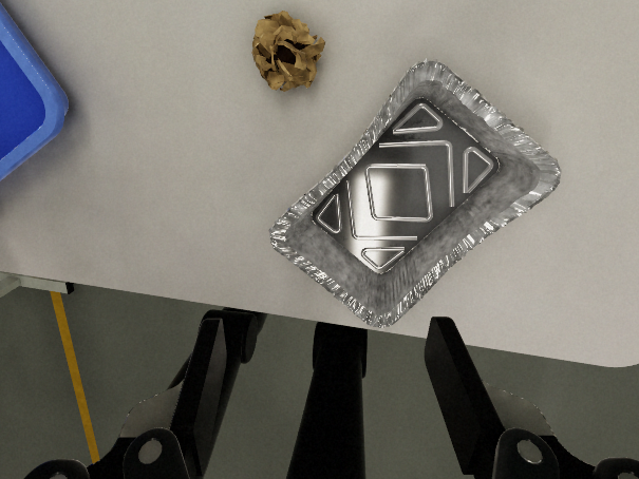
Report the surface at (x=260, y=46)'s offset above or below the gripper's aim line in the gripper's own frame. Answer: It's 65 mm up.
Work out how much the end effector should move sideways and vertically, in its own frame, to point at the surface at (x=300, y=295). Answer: It's 8 mm left and 209 mm down in the gripper's frame.
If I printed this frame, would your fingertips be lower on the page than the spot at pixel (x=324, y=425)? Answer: No.
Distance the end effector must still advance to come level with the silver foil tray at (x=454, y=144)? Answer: That'd be 234 mm.
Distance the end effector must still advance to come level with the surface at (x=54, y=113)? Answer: That'd be 265 mm.
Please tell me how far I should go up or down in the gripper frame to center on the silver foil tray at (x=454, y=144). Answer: Shift 20 mm down.
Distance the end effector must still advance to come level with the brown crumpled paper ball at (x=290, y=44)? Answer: That'd be 232 mm.
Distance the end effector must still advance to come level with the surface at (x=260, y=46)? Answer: That'd be 240 mm.
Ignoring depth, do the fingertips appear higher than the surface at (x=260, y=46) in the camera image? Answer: No.
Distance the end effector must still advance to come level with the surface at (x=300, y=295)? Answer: That'd be 238 mm.
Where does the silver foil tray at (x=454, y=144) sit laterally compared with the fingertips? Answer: About 136 mm right.
